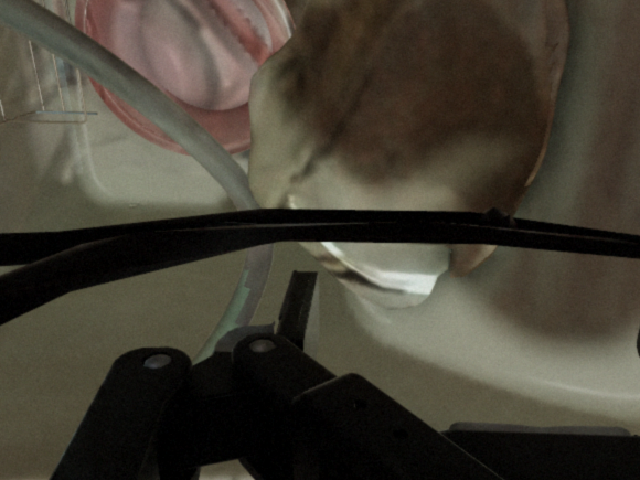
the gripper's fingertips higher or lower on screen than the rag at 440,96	Lower.
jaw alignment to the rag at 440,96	Left 0.001 m and up 0.039 m.
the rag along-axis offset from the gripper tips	0.112 m.
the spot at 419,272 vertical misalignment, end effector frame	Down 0.055 m.
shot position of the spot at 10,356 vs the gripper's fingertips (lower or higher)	Lower.
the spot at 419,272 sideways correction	Left 0.006 m.
